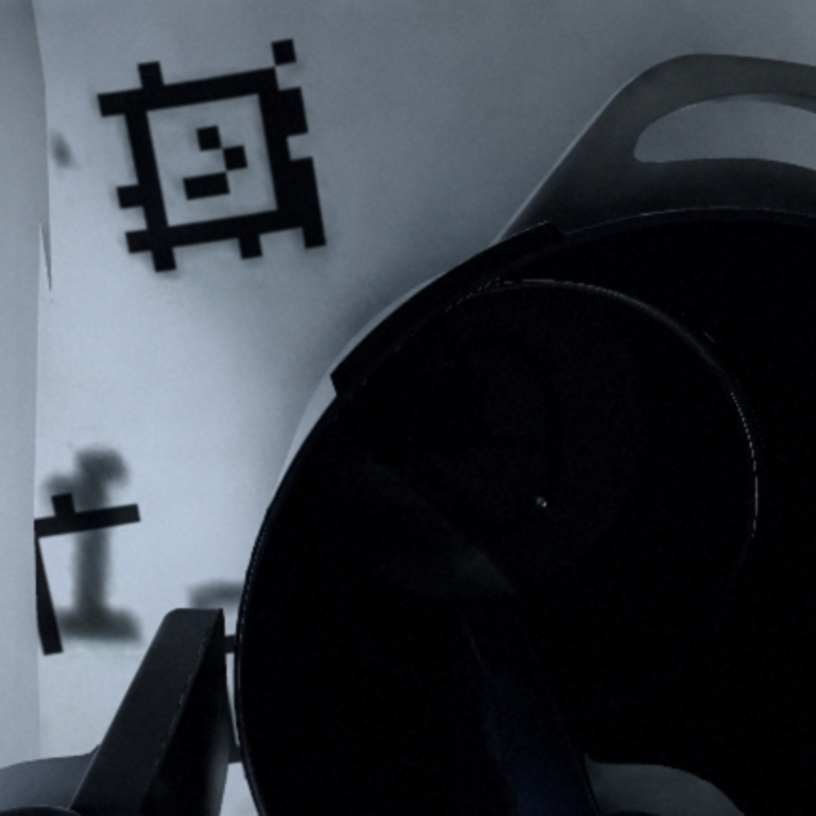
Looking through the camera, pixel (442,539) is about 17.6 centimeters away.
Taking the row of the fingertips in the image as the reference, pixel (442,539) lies above it.
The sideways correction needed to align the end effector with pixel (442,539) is 2.0 centimeters to the right.
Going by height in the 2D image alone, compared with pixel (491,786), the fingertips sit higher.
